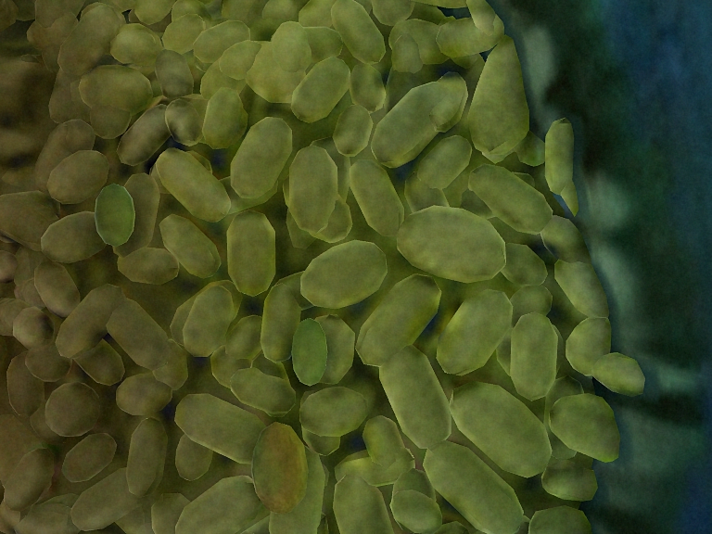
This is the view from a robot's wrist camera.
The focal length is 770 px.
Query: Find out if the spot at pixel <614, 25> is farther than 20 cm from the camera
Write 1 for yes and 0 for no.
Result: 0
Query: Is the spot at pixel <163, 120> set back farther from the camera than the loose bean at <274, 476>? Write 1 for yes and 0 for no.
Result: 1
